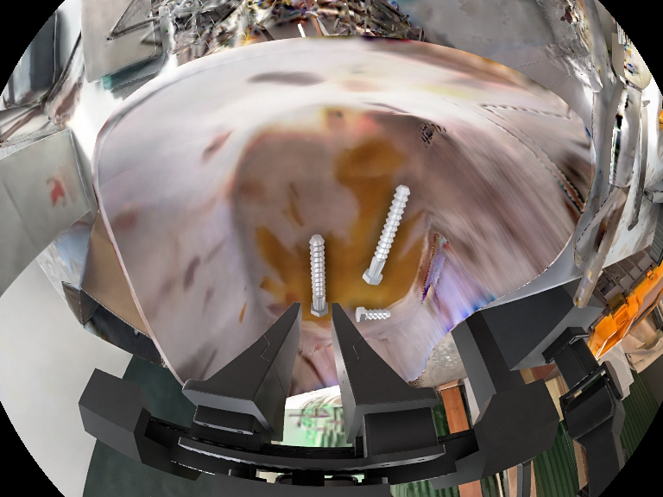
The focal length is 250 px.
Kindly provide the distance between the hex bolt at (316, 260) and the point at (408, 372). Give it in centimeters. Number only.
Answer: 11.0
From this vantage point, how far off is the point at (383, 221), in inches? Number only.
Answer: 5.1
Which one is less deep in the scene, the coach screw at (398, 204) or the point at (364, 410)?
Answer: point at (364, 410)
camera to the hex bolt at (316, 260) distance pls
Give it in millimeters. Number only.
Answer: 132
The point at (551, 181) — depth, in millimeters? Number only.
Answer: 51
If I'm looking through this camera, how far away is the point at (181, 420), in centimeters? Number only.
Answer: 41.5
